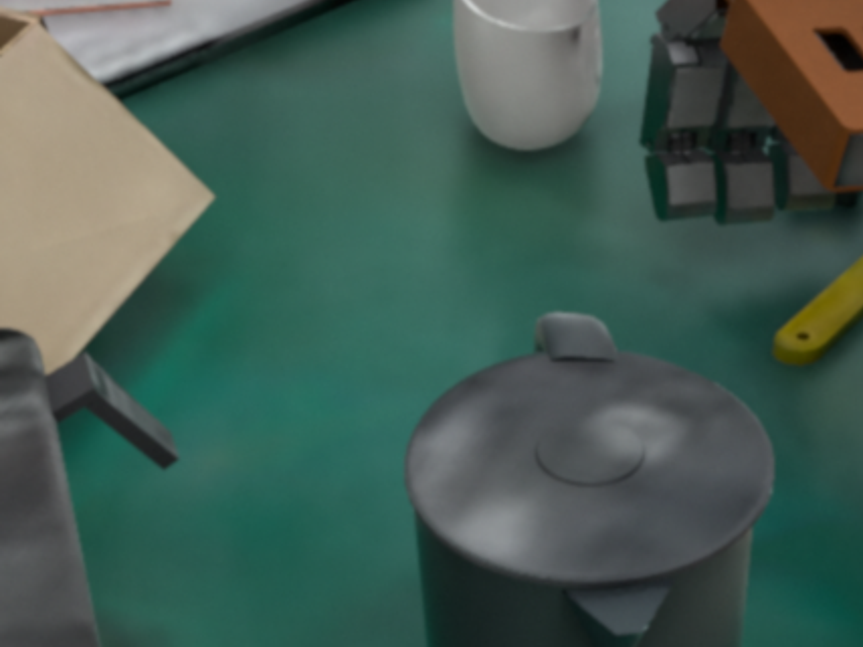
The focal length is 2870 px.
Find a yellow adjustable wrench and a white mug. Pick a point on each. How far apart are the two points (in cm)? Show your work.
Yellow adjustable wrench: at (849, 310), depth ~ 147.6 cm
White mug: at (536, 75), depth ~ 155.4 cm
Difference across the image ~ 20.8 cm
Depth difference = 155.4 - 147.6 = 7.8 cm
Straight-line distance = sqrt(difference across the image**2 + depth difference**2) = sqrt(20.8**2 + 7.8**2) = 22.2 cm
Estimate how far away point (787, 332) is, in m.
1.458
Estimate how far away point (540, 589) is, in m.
1.036
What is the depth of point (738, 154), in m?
1.499
